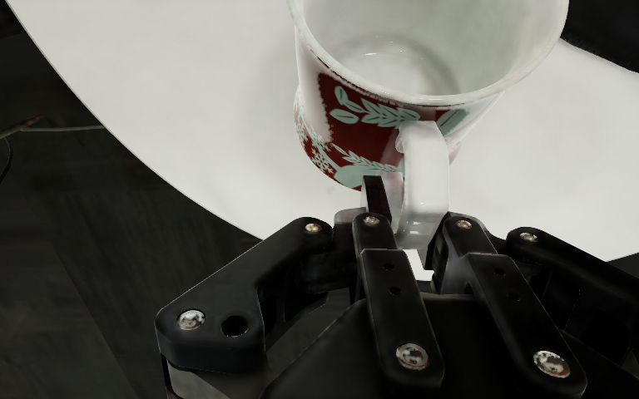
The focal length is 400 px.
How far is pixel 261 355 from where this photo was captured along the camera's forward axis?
0.085 meters

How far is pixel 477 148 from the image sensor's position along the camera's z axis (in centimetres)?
26.9

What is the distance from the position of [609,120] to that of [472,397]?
0.253 m

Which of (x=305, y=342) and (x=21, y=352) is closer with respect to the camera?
(x=305, y=342)

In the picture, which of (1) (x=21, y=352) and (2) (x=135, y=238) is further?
(1) (x=21, y=352)

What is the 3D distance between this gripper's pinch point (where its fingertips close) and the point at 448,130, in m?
0.041

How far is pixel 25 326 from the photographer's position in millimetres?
1511

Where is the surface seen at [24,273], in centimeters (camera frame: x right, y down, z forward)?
(-101.2, 25.3, 136.1)

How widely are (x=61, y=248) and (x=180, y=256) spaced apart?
0.395 metres

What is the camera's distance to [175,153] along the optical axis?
28.7 centimetres

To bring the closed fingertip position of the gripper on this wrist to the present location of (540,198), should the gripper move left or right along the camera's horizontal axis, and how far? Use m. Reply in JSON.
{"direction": "right", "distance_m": 0.127}

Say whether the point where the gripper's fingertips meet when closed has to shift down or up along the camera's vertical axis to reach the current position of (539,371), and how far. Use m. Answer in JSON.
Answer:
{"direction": "down", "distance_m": 0.032}

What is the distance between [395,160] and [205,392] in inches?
4.48

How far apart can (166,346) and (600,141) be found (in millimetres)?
288

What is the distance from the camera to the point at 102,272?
1332 mm

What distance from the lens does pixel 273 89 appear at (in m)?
0.258

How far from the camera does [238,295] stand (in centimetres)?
9.2

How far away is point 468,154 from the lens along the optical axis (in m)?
0.271

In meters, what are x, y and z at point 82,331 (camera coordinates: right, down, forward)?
(-0.896, 0.499, 1.501)

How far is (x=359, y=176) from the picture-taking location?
7.41 inches

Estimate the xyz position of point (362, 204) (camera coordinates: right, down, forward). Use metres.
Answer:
(0.018, 0.002, 0.162)

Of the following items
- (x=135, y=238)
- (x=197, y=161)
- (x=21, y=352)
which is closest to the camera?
(x=197, y=161)

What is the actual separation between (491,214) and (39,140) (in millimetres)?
1209

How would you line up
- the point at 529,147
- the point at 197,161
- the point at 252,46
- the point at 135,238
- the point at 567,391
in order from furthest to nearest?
the point at 135,238
the point at 197,161
the point at 529,147
the point at 252,46
the point at 567,391

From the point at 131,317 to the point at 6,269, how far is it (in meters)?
0.439

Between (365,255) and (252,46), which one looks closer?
(365,255)

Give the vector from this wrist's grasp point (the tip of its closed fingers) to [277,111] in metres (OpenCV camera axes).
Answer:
(-0.060, -0.058, 0.094)
